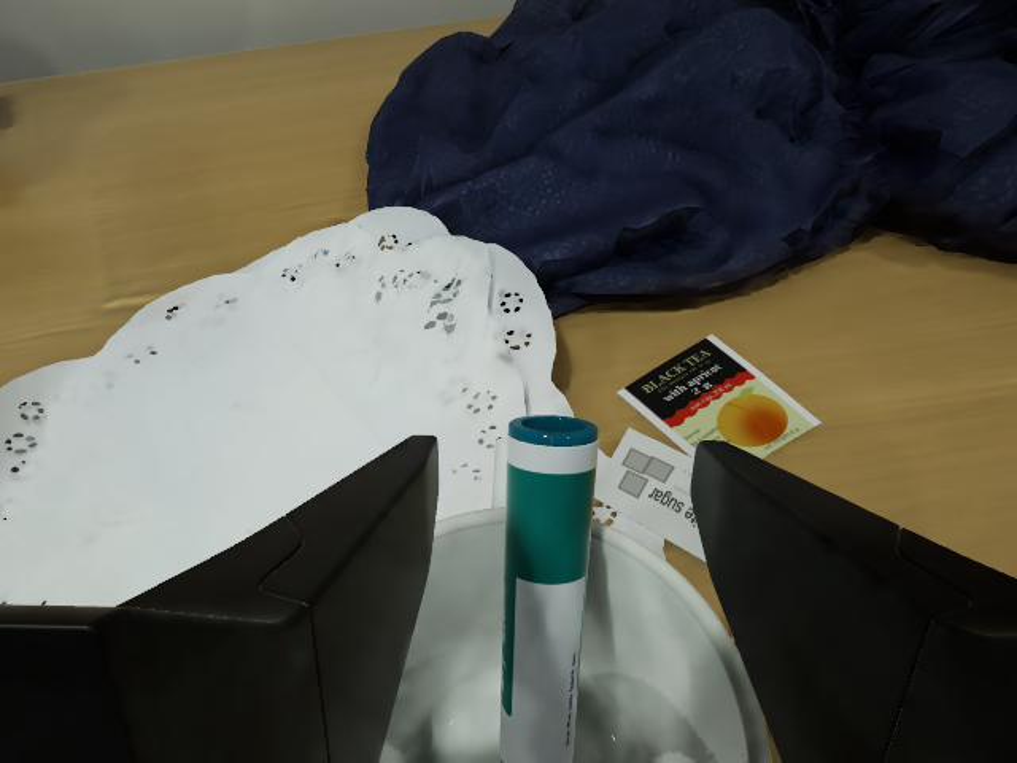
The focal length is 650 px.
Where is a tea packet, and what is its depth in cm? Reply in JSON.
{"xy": [688, 402], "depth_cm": 28.0}
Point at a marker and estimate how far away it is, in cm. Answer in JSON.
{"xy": [539, 517], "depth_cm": 13.1}
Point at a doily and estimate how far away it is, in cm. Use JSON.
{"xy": [507, 264], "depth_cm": 29.2}
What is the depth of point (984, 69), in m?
0.314
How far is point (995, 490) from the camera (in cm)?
24.4
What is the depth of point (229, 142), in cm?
48.7
